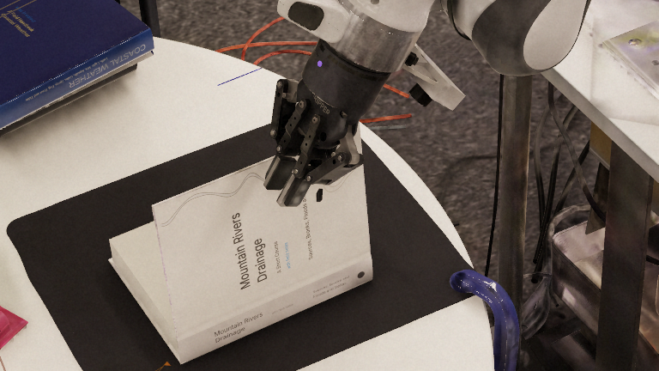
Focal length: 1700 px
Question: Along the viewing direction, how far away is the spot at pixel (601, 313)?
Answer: 2.33 m

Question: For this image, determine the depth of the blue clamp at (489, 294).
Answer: 1.83 m

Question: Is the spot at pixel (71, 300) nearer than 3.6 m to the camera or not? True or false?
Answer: true

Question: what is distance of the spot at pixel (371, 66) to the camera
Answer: 1.55 m

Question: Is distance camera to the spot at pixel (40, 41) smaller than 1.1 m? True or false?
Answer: false

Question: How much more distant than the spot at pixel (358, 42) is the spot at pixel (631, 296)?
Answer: 0.69 m

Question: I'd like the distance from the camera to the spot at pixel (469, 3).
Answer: 1.54 m

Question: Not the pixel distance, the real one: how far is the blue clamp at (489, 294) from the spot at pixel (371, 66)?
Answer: 0.38 m

